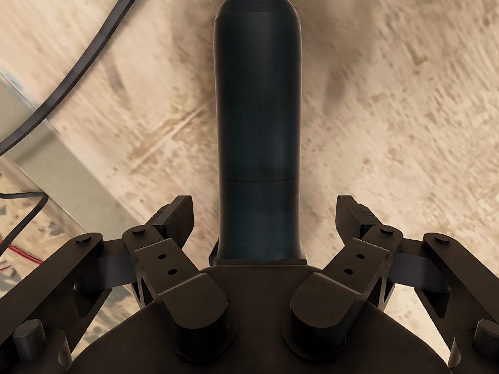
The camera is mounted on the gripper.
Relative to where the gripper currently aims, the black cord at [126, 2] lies 3.9 inches left and 5.1 inches up.
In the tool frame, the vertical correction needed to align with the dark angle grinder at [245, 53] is 3.5 inches up.
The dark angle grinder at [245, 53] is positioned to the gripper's left.
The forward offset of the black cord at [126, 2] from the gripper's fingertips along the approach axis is 2.2 inches.
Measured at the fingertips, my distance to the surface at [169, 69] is 5.2 inches.
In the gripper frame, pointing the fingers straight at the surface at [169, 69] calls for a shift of 3.0 inches left and 3.4 inches up.
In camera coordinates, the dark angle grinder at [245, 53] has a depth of 5.4 inches.
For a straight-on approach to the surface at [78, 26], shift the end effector 5.6 inches left and 4.6 inches up.
